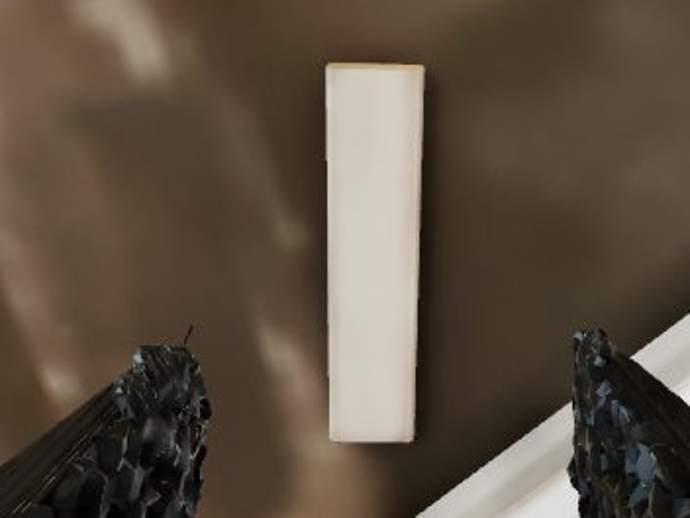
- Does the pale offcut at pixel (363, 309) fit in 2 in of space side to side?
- Yes
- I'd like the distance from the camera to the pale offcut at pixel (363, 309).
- It's about 162 mm away.
